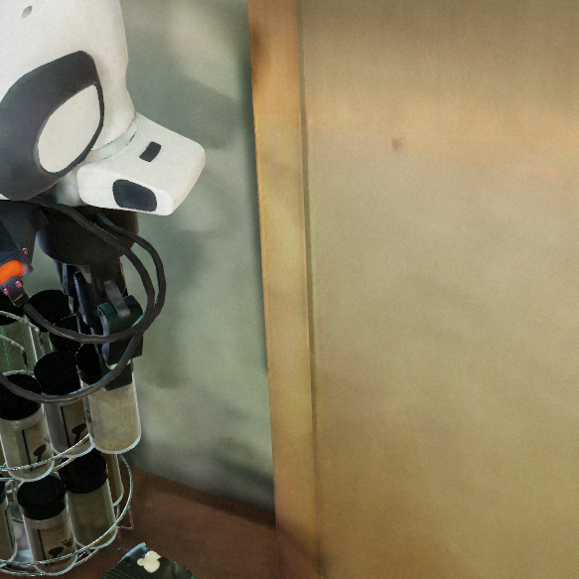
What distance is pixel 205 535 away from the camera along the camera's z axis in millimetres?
1727

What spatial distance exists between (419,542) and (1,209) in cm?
48.2

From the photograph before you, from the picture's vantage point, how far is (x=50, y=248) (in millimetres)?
1301

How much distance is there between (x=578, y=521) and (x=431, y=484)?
0.125 meters

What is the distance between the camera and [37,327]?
1.575 metres

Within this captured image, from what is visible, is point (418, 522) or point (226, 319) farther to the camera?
point (226, 319)

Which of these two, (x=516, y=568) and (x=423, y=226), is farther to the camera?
(x=516, y=568)

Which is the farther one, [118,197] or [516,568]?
[516,568]

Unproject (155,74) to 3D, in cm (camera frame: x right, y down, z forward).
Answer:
(-10.8, -17.3, 146.7)

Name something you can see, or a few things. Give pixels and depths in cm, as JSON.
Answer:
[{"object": "spice rack", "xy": [25, 569], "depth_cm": 170.0}]

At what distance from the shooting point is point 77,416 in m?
1.574

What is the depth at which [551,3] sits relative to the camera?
1183 millimetres

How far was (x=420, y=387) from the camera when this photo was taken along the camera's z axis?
1.421 m

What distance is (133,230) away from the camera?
1311 millimetres

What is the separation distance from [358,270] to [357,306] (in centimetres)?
3.4

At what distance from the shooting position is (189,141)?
1.278m

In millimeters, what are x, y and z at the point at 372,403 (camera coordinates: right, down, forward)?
(67, 91, 1455)

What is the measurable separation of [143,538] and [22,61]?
702 mm
